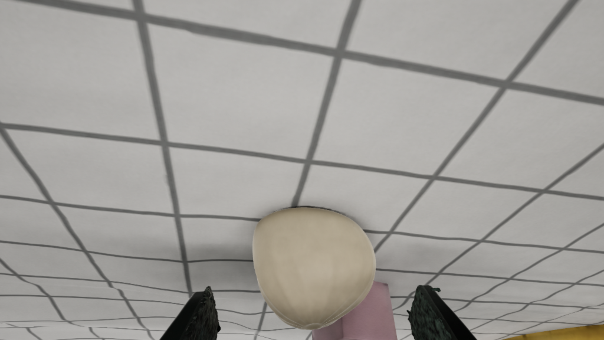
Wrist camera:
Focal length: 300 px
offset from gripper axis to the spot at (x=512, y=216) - 8.8 cm right, 2.3 cm up.
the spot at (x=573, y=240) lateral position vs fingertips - 12.9 cm right.
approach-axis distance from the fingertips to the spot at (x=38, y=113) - 0.6 cm.
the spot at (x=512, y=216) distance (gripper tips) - 9.5 cm.
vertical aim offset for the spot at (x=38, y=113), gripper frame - 7.7 cm up.
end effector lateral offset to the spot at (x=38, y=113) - 8.2 cm left.
